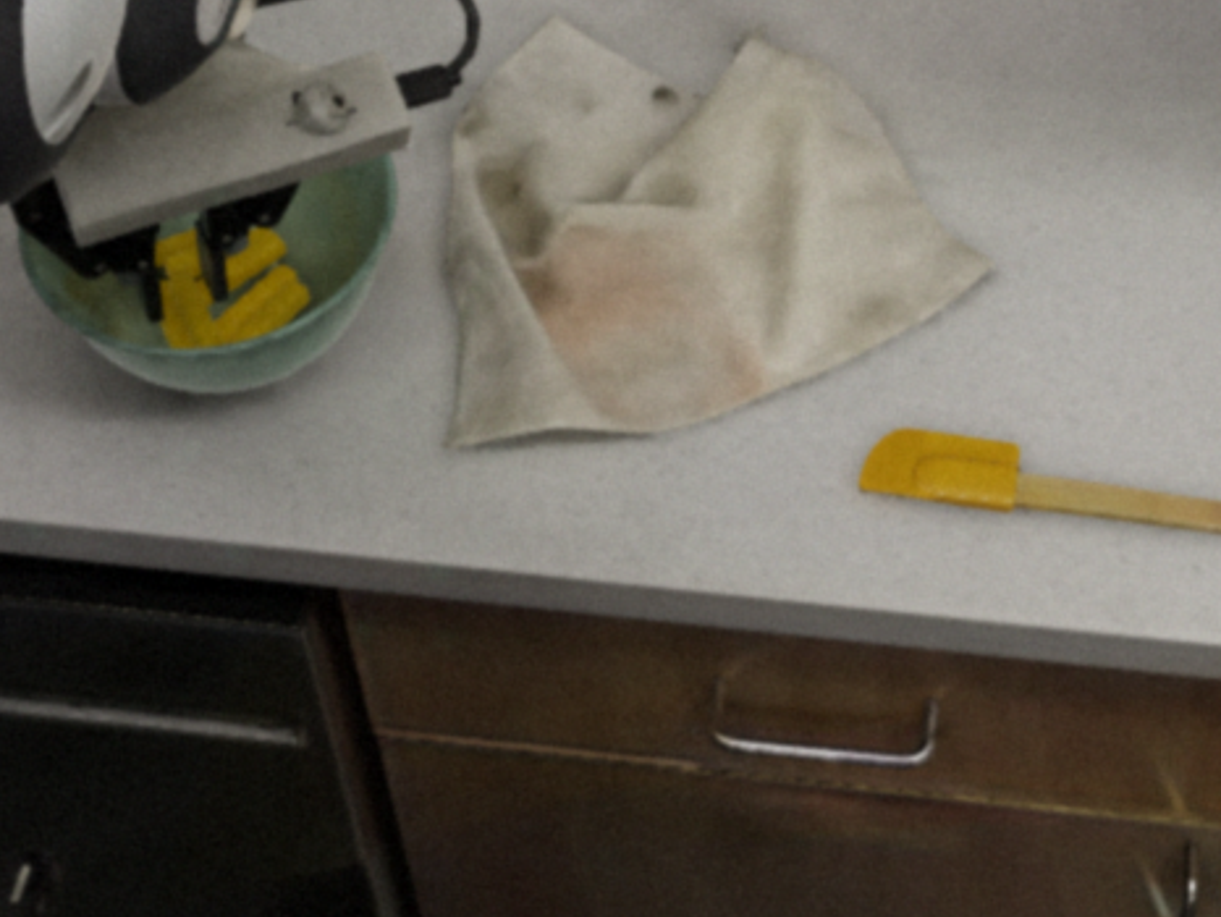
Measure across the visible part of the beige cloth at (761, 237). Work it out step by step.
Physical size ≈ 24.9 cm
Endpoints: (445, 230), (961, 242)
Size in the image = √((961 - 445)² + (242 - 230)²) = 516 px
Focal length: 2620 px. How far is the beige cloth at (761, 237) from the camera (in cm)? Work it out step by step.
Distance = focal length · physical size / size in the image = 2620 · 24.9 / 516 = 126.4 cm
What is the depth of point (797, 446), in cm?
120.7
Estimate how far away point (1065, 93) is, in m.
1.35
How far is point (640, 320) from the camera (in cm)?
124.3
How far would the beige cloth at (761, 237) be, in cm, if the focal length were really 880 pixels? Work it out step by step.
Distance = focal length · physical size / size in the image = 880 · 24.9 / 516 = 42.5 cm
